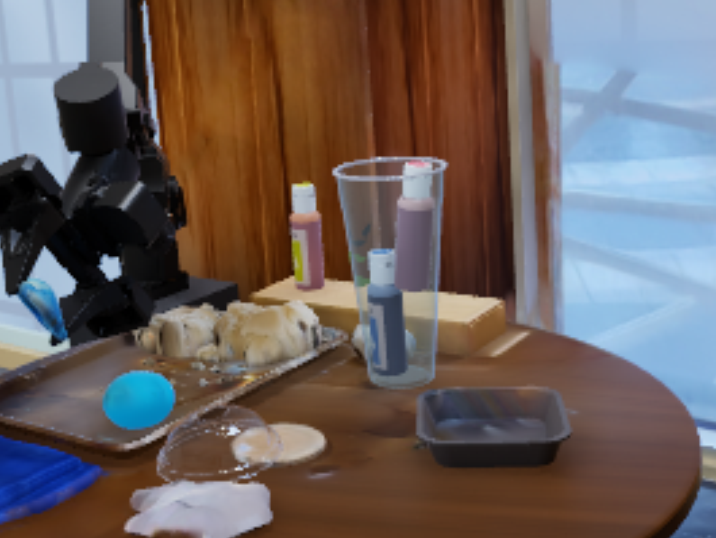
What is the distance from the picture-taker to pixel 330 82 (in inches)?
51.51

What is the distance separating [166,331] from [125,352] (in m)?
0.06

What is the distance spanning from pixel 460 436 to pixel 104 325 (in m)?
0.34

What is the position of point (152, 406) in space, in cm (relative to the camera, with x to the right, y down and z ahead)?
(-15.8, 10.6, 92.1)

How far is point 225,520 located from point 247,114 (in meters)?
0.71

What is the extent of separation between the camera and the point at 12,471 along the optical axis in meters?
0.84

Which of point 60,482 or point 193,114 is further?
point 193,114

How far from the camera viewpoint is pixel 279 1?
52.00 inches

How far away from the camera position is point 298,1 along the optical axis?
51.41 inches

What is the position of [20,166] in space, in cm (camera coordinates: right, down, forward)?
(-26.8, -8.1, 93.1)

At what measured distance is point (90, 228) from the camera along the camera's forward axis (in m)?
0.99

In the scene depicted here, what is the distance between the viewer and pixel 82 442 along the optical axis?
891 mm

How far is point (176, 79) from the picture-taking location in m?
1.44

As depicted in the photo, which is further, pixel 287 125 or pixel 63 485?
pixel 287 125

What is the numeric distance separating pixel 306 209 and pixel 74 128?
0.27m

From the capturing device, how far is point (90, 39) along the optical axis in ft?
3.71

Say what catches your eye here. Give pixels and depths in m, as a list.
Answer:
- grey plastic container (474, 436): 0.900 m
- small bottle (312, 260): 1.185 m
